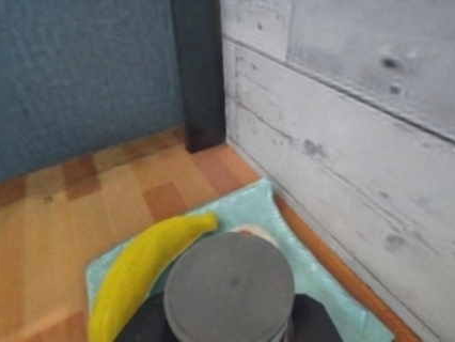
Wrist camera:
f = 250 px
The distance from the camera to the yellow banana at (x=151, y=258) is six inches.
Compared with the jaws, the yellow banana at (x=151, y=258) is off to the left.
